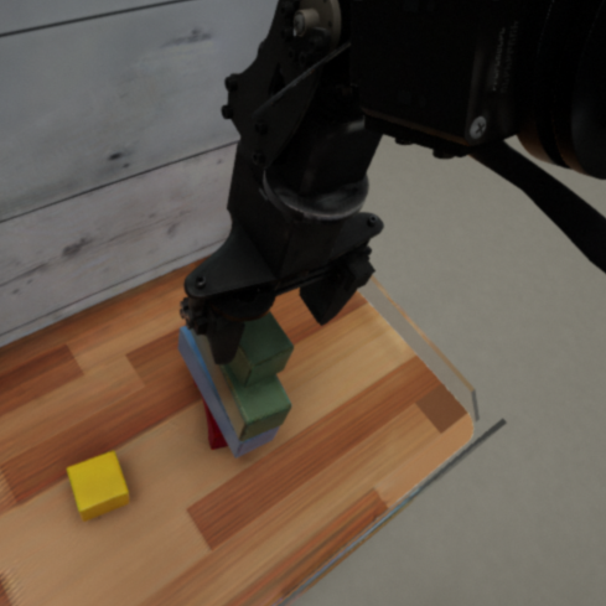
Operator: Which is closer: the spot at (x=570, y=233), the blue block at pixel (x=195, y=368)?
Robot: The spot at (x=570, y=233)
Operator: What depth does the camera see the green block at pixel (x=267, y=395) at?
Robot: ~32.3 centimeters
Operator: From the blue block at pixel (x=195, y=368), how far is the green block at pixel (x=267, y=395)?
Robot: ~6.8 centimeters
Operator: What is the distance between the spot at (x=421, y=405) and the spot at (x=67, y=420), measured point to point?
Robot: ~26.4 centimeters
